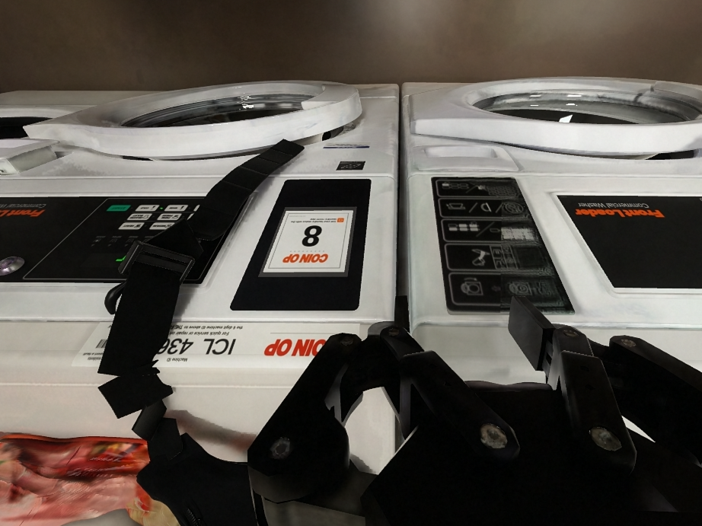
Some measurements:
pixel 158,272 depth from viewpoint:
23.4 centimeters
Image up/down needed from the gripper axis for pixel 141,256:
up
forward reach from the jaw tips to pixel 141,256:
5.6 centimeters
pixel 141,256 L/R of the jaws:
left
